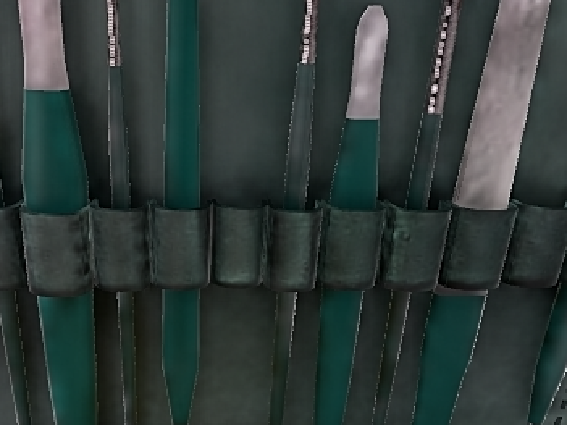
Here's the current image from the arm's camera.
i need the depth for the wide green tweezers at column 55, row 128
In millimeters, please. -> approximately 71 mm
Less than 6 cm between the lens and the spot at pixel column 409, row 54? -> no
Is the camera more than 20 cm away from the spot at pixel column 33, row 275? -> no
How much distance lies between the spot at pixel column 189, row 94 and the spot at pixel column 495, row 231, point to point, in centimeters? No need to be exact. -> approximately 5 cm
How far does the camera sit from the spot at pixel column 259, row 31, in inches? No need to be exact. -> approximately 3 in
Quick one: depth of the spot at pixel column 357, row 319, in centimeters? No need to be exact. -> approximately 9 cm
